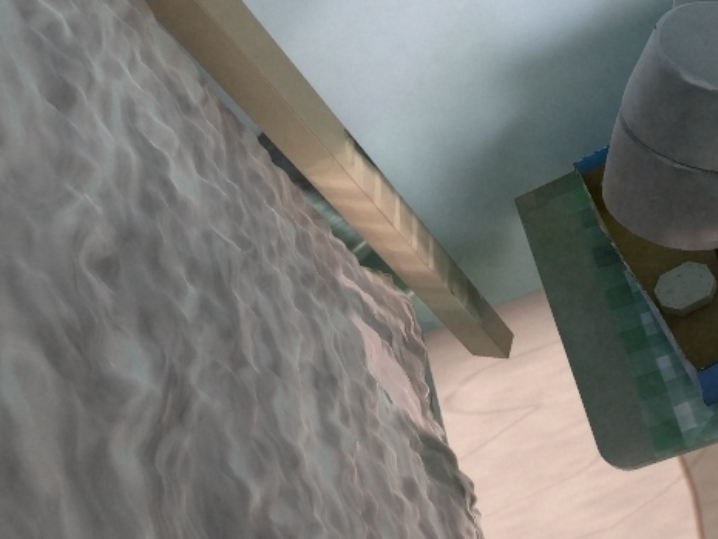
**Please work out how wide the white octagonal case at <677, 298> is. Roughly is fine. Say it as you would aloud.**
seven centimetres

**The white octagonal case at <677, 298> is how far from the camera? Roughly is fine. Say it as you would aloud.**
one hundred fifteen centimetres

